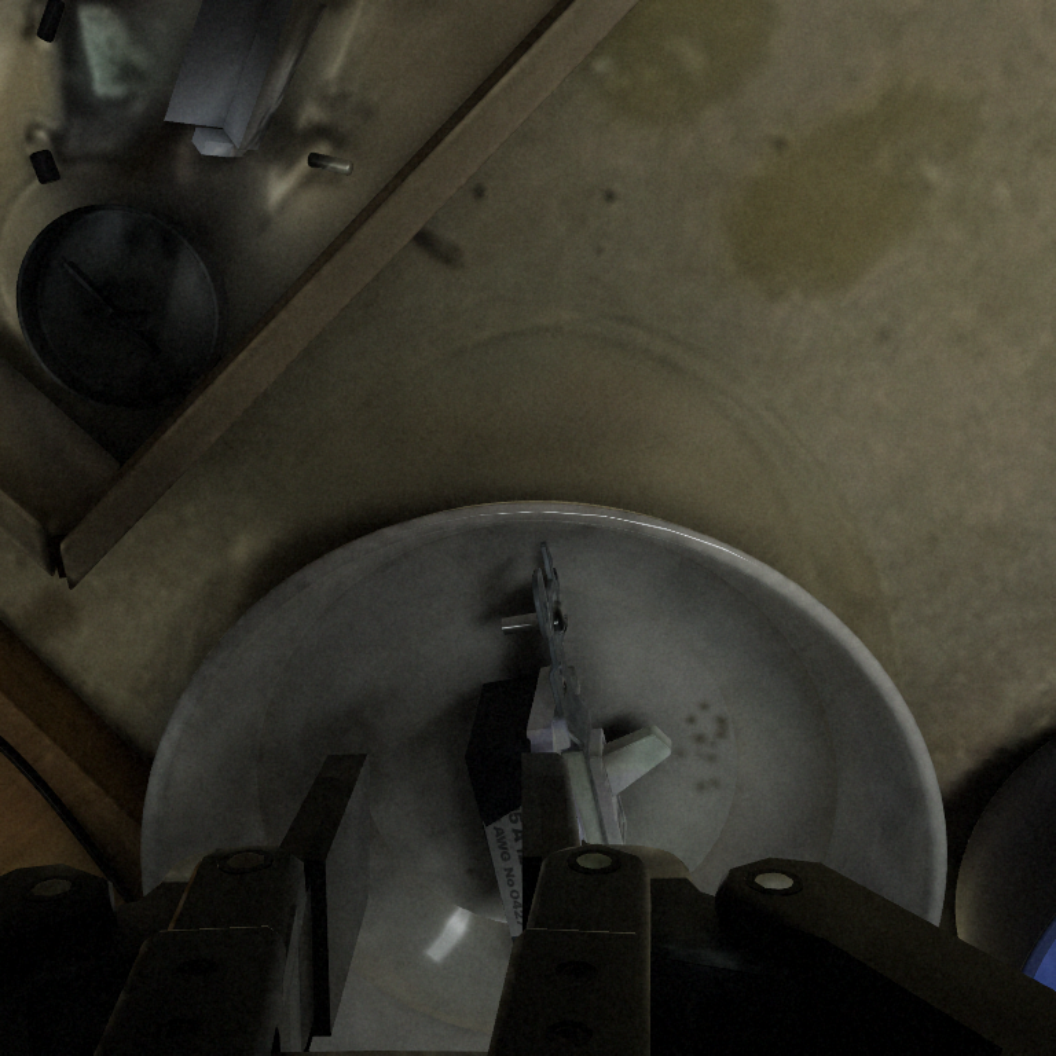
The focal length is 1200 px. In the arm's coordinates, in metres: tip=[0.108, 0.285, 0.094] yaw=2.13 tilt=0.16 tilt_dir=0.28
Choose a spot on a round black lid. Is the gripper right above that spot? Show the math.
Round black lid: pixel (106, 318)
Going straight down, the gripper lands at: (489, 619)
Offset right in the picture ≈ -0.074 m
Offset up in the picture ≈ 0.061 m
Picture right, in the arm's axes = (cos(yaw), sin(yaw)) = (cos(2.13), sin(2.13)) = (-0.531, 0.848)
Picture up, in the arm's axes = (-sin(yaw), cos(yaw)) = (-0.848, -0.531)
Move = offset right * picture right + offset up * picture up = -0.074 * (-0.531, 0.848) + 0.061 * (-0.848, -0.531) = (-0.012, -0.095) m
Target = tip + move = (0.108, 0.285) + (-0.012, -0.095) = (0.096, 0.190) m
Length of the move = sqrt((-0.012)^2 + (-0.095)^2) = 0.096 m
Lined up (within 0.02 m)? 0.096 >= 0.02, so no
